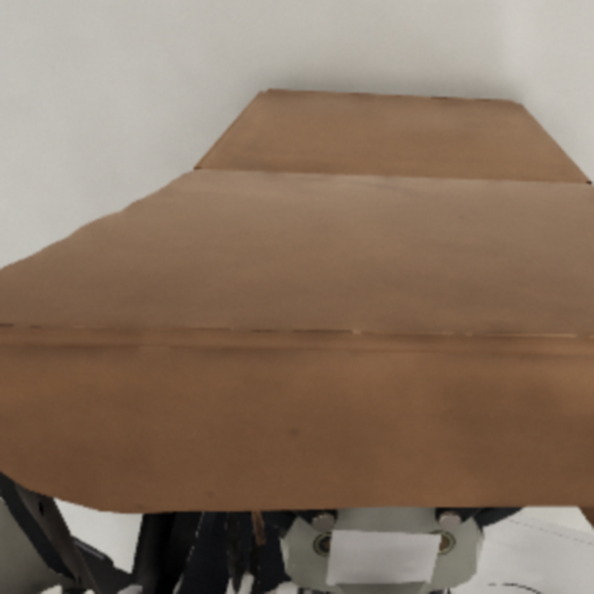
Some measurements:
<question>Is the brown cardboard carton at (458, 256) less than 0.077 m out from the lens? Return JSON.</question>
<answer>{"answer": true}</answer>
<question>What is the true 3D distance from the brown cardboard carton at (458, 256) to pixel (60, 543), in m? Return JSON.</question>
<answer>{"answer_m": 0.081}</answer>
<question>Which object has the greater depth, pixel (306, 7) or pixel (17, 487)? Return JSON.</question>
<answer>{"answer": "pixel (306, 7)"}</answer>
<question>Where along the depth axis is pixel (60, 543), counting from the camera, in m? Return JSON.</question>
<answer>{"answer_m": 0.099}</answer>
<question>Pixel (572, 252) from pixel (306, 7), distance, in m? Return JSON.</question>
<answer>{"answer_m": 0.141}</answer>
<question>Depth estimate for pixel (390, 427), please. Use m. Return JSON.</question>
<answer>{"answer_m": 0.048}</answer>
